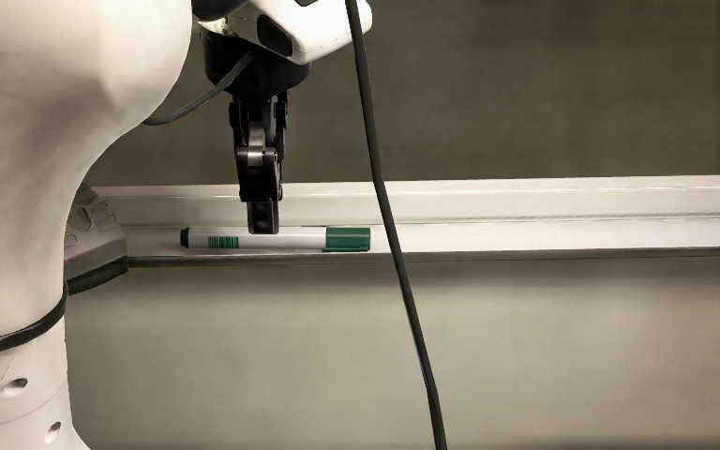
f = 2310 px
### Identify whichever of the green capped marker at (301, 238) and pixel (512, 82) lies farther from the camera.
pixel (512, 82)

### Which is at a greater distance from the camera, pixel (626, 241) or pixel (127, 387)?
pixel (127, 387)

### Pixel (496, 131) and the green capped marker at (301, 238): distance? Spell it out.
thirty-nine centimetres

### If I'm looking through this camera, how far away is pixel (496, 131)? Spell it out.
two hundred eight centimetres

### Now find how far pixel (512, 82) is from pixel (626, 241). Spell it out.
thirty-four centimetres

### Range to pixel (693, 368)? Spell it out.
two hundred nineteen centimetres

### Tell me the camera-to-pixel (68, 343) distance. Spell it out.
two hundred seventeen centimetres

